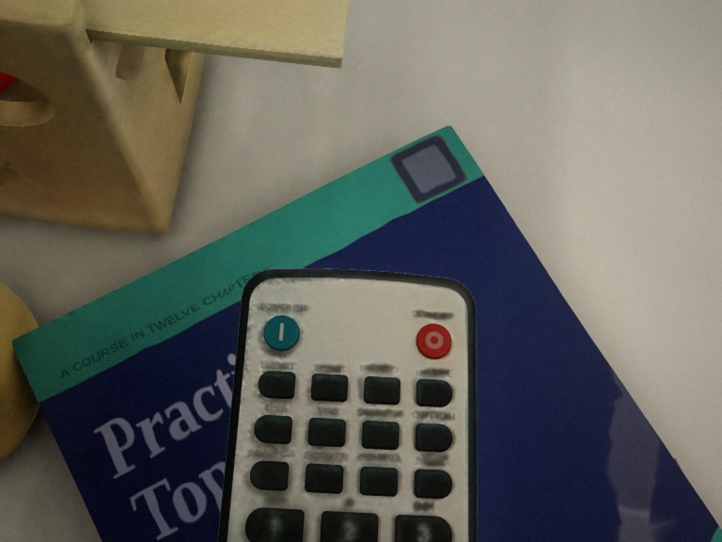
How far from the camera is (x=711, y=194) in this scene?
35.9 cm

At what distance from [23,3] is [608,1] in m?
0.298

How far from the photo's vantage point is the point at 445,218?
0.292 metres

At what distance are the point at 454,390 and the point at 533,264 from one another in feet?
0.472

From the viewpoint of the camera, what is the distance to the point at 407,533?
0.470ft

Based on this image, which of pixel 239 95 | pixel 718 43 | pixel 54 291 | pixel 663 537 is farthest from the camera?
pixel 718 43

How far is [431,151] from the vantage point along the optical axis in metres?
0.302

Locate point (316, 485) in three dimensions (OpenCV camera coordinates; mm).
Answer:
(-9, 41, 145)

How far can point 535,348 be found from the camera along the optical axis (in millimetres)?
276

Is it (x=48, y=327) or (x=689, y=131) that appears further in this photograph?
(x=689, y=131)

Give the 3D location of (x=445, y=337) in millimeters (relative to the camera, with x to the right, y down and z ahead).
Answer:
(17, 14, 156)

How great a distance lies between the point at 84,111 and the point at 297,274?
4.81 inches

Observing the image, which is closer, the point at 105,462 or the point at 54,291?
the point at 105,462

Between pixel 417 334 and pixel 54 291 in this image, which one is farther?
pixel 54 291

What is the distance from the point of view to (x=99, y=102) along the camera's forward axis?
23.7 centimetres

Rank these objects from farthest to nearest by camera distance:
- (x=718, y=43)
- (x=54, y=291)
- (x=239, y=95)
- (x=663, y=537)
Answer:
(x=718, y=43) → (x=239, y=95) → (x=54, y=291) → (x=663, y=537)

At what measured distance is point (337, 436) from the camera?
0.488ft

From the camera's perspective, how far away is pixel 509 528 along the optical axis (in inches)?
10.04

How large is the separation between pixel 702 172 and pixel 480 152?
0.349ft

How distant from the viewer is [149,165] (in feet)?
0.959

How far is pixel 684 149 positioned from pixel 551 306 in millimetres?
139

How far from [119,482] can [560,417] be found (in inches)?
6.00

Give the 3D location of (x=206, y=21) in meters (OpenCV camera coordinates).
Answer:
(-0.044, -0.071, 0.217)
